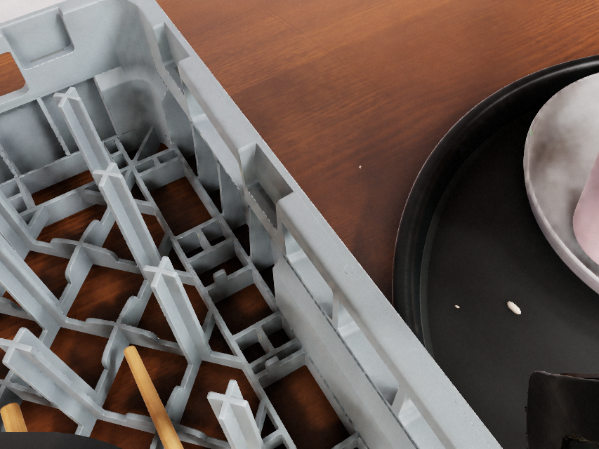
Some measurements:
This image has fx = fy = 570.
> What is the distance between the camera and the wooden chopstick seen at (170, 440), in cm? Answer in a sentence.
The wooden chopstick seen at (170, 440) appears at a camera distance of 22.8 cm.
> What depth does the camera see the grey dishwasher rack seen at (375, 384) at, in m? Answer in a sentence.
Looking through the camera, the grey dishwasher rack seen at (375, 384) is about 0.211 m away.
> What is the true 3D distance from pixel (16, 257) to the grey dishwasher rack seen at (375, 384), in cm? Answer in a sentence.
The 3D distance between pixel (16, 257) and the grey dishwasher rack seen at (375, 384) comes to 15.8 cm.
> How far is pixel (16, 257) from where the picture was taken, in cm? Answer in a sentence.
The range from the camera to pixel (16, 257) is 24.0 cm.
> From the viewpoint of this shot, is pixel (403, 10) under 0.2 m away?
no
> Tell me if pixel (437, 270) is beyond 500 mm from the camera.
no
